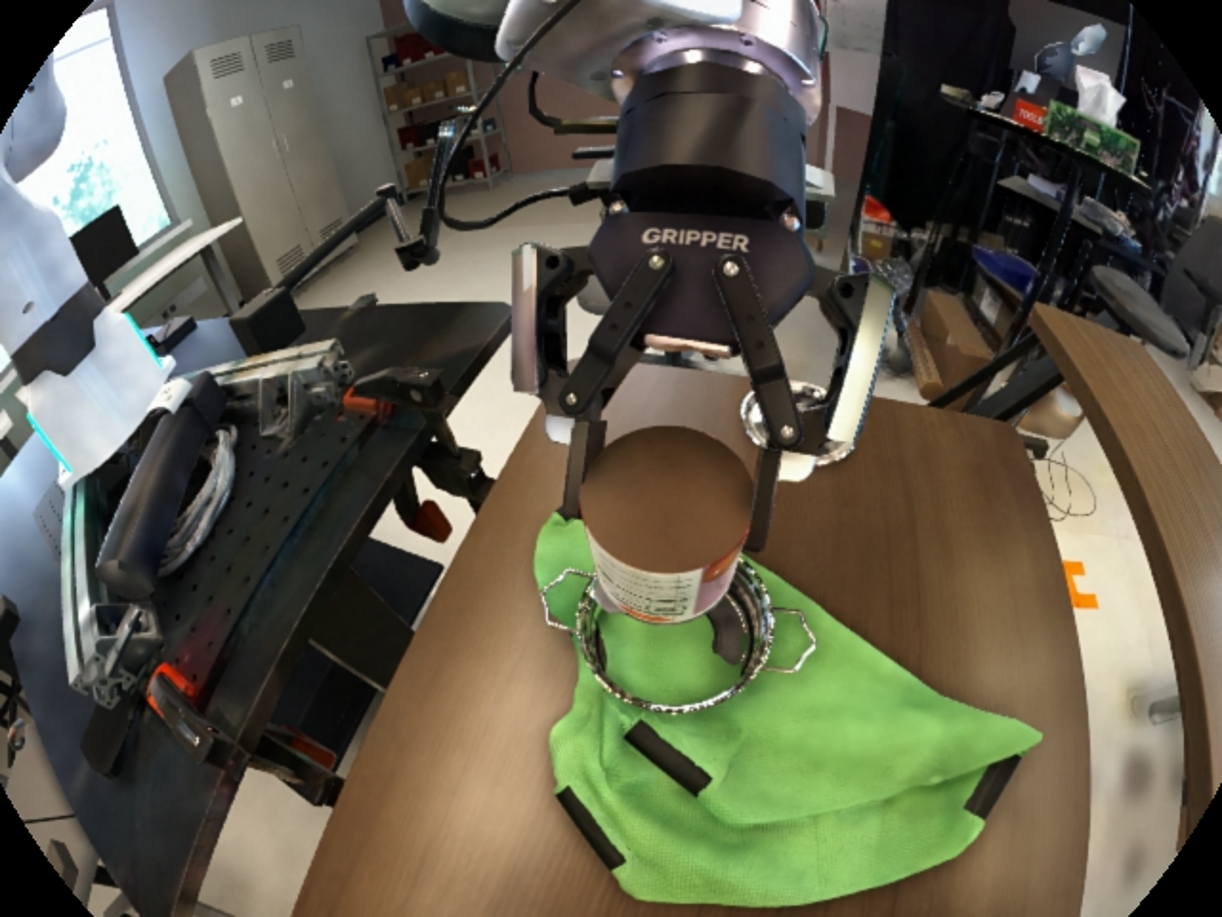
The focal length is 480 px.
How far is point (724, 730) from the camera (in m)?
0.210
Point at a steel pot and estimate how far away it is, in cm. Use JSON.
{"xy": [757, 621], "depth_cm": 23.6}
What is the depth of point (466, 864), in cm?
17.2
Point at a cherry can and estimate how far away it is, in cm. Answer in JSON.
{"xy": [694, 516], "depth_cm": 16.3}
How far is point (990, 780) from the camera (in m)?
0.154
